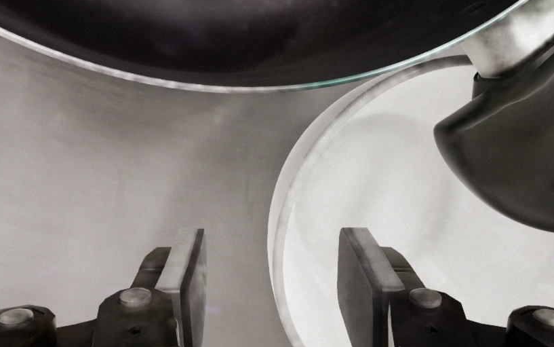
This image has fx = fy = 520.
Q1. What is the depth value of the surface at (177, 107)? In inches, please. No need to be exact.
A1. 9 in

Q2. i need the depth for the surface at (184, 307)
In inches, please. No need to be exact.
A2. 4 in

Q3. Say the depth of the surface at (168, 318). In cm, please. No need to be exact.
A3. 8 cm

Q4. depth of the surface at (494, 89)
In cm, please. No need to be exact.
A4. 15 cm

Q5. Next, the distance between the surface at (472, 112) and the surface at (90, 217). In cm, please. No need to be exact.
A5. 16 cm

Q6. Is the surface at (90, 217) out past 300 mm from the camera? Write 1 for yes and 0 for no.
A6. 0

